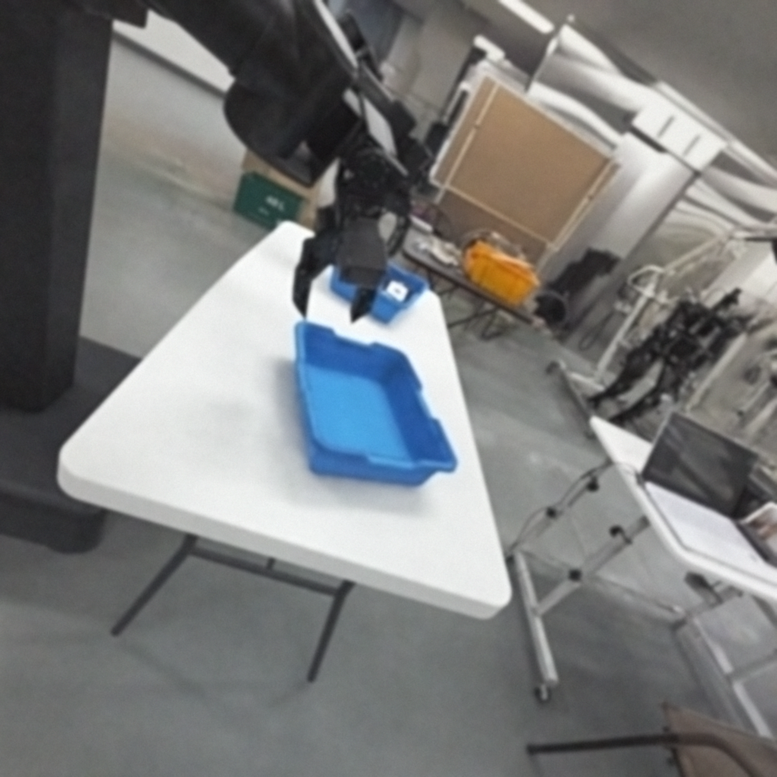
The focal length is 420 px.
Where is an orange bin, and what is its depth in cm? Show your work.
Location: (482, 256)
Edges: (467, 256), (531, 290)
Apparent span = √((531 - 467)² + (290 - 256)²) = 72 px
Real span ≈ 36.3 cm
Distance from the camera = focal length × real span / apparent span = 420 × 36.3 / 72 = 211.7 cm
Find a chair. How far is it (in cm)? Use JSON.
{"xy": [693, 748], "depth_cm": 92.6}
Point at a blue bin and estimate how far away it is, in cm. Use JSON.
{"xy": [353, 398], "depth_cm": 77.8}
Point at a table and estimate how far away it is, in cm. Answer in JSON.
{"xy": [738, 578], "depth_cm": 105.9}
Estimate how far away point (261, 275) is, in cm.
100.7
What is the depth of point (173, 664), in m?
0.983
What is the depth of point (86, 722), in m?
0.846
